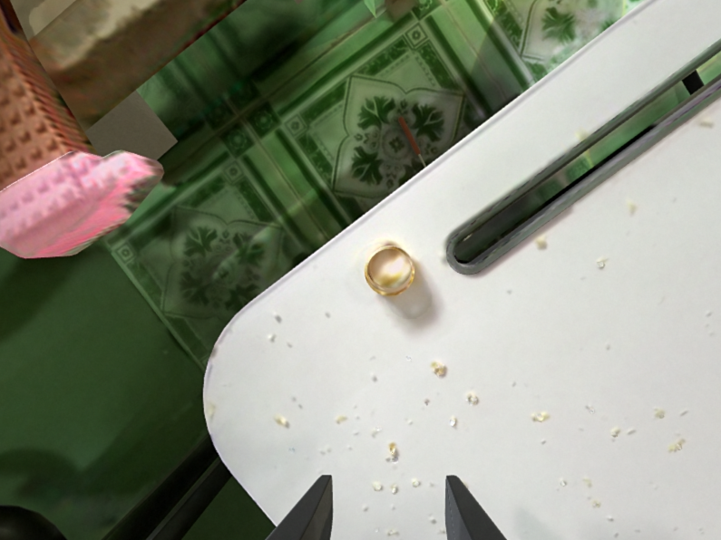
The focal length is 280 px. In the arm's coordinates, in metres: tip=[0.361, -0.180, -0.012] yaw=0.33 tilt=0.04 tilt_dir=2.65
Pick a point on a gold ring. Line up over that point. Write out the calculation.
Gold ring: pixel (398, 290)
Where the gripper would land: (395, 377)
Error right in the image ≈ 0.002 m
Error up in the image ≈ 0.046 m
Image right, in the arm's axes = (cos(yaw), sin(yaw)) = (cos(0.33), sin(0.33)) = (0.946, 0.324)
Image up, in the arm's axes = (-sin(yaw), cos(yaw)) = (-0.324, 0.946)
Move = error right * image right + error up * image up = 0.002 * (0.946, 0.324) + 0.046 * (-0.324, 0.946) = (-0.013, 0.044) m
Goal = tip + move = (0.361, -0.180) + (-0.013, 0.044) = (0.348, -0.136) m
Distance to move = sqrt((-0.013)^2 + 0.044^2) = 0.046 m
Lined up to begin with (within 0.02 m)? 0.046 >= 0.02, so no
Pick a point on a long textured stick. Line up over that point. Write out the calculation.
Long textured stick: pixel (31, 171)
Where the gripper would land: (395, 377)
Error right in the image ≈ -0.131 m
Error up in the image ≈ 0.095 m
Image right, in the arm's axes = (cos(yaw), sin(yaw)) = (cos(0.33), sin(0.33)) = (0.946, 0.324)
Image up, in the arm's axes = (-sin(yaw), cos(yaw)) = (-0.324, 0.946)
Move = error right * image right + error up * image up = -0.131 * (0.946, 0.324) + 0.095 * (-0.324, 0.946) = (-0.155, 0.047) m
Goal = tip + move = (0.361, -0.180) + (-0.155, 0.047) = (0.206, -0.133) m
Distance to move = sqrt((-0.155)^2 + 0.047^2) = 0.162 m
Lined up to begin with (within 0.02 m)? 0.162 >= 0.02, so no
